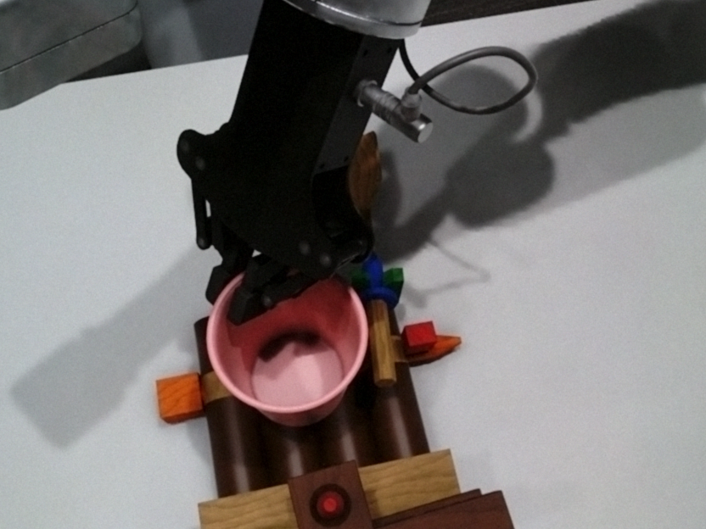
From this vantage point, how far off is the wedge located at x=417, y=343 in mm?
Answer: Approx. 392 millimetres.
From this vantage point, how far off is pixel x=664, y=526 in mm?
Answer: Approx. 403 millimetres.
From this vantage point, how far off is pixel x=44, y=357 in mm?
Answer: Approx. 435 millimetres.
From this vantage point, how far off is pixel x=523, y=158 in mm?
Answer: Approx. 493 millimetres.
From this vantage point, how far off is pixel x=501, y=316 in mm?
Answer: Approx. 449 millimetres.
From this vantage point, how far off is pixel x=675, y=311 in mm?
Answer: Approx. 452 millimetres.
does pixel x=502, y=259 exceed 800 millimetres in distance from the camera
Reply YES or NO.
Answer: NO.
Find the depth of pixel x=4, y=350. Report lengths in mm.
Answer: Approx. 437 millimetres.
